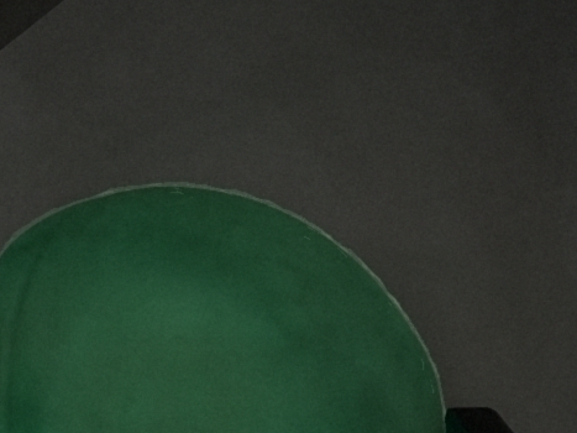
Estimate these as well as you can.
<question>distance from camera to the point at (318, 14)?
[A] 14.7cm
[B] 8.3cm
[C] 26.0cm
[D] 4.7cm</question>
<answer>C</answer>
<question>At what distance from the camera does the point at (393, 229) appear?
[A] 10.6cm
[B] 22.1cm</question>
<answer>B</answer>
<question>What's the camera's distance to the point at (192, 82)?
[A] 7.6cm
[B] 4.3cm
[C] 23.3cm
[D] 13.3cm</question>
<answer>C</answer>
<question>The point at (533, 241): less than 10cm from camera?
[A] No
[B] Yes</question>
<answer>A</answer>
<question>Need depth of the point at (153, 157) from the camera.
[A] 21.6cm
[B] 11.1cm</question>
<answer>A</answer>
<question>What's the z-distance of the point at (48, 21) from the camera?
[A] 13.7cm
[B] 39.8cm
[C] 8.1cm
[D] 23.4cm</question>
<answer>D</answer>
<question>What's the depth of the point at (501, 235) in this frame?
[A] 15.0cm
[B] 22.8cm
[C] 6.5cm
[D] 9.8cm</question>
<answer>B</answer>
